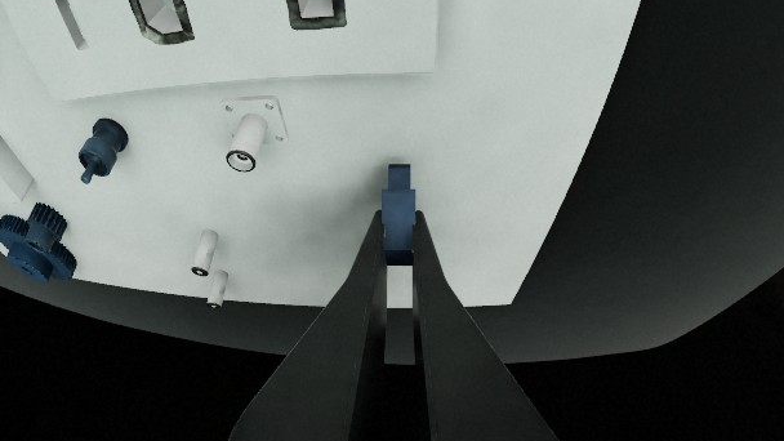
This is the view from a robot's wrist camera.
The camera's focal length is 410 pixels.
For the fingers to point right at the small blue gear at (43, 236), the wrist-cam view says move down.
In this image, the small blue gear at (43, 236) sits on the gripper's left.
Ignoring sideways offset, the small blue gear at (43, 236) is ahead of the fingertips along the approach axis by 0.012 metres.
